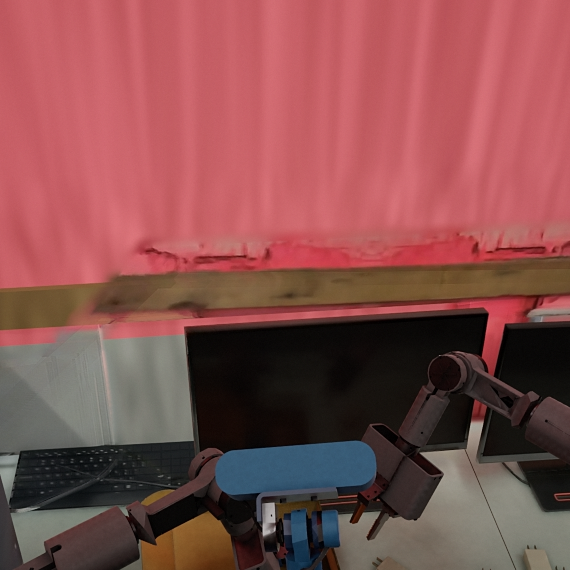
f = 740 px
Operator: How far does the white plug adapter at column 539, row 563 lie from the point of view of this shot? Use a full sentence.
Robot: The photo places the white plug adapter at column 539, row 563 at a depth of 1.26m.
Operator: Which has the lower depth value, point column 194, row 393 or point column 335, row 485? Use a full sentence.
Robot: Of point column 194, row 393 and point column 335, row 485, the shallower in depth is point column 335, row 485.
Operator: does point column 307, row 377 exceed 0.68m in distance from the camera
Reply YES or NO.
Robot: YES.
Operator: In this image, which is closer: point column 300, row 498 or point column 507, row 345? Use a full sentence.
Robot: Comparing how far point column 300, row 498 and point column 507, row 345 are from the camera, the nearer is point column 300, row 498.
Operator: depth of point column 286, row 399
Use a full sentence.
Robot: In this image, the depth of point column 286, row 399 is roughly 1.28m.
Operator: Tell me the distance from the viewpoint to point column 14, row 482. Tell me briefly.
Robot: The depth of point column 14, row 482 is 1.39m.
